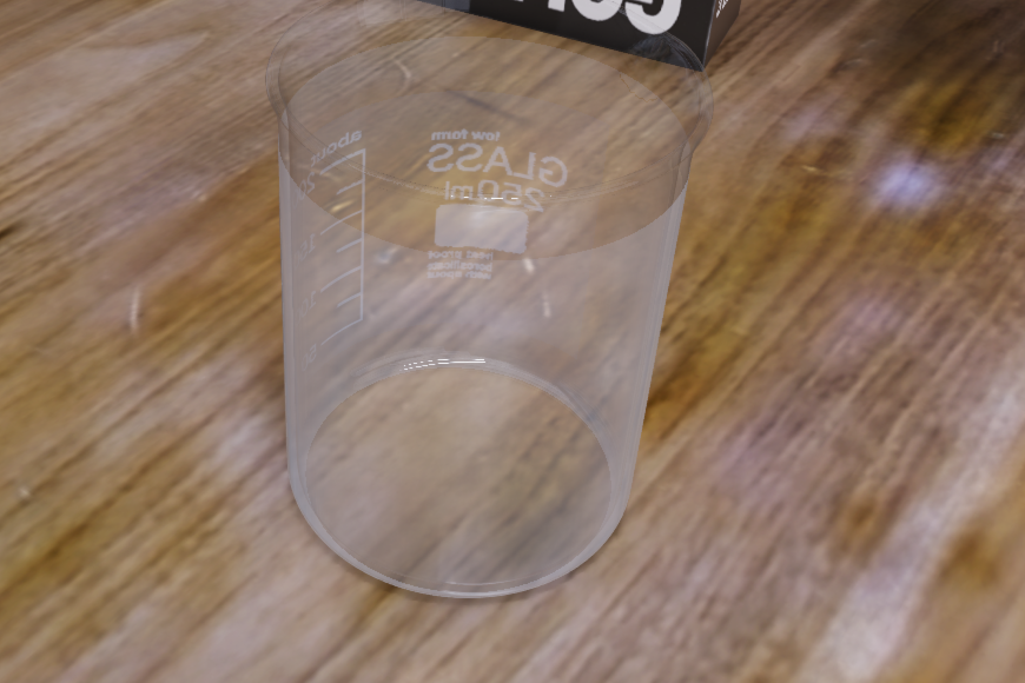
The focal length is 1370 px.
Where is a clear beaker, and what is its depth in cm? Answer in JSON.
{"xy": [543, 232], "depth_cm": 20.4}
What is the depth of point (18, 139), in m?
0.378
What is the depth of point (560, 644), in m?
0.250
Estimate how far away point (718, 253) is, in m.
0.348
